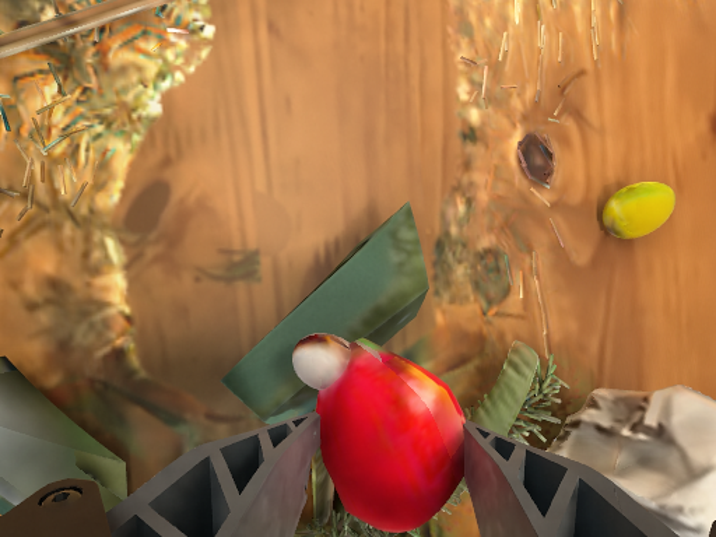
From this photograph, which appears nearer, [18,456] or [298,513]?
[298,513]

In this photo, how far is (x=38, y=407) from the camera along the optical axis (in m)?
0.133

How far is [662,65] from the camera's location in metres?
0.212

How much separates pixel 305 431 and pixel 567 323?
15.8 centimetres

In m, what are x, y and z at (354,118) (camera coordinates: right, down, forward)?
(-0.001, -0.062, 0.173)

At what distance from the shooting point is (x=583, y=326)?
0.666 feet

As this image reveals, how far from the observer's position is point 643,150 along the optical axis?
0.210m

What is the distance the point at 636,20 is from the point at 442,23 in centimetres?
10.6

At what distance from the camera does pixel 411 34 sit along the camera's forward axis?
178 mm

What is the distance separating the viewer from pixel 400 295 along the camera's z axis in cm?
14.2

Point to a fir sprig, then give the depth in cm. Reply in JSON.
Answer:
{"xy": [504, 416], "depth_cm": 15.8}

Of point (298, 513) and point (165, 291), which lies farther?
point (165, 291)

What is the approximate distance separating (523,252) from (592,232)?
0.129 ft

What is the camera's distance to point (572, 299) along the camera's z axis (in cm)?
20.1

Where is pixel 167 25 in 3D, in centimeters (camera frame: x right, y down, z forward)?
(-7.1, -9.0, 15.5)

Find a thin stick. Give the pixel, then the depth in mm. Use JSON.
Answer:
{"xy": [81, 20], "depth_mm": 134}

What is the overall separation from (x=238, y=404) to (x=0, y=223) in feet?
0.343

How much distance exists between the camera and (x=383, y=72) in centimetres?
17.6

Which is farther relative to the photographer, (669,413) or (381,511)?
(669,413)
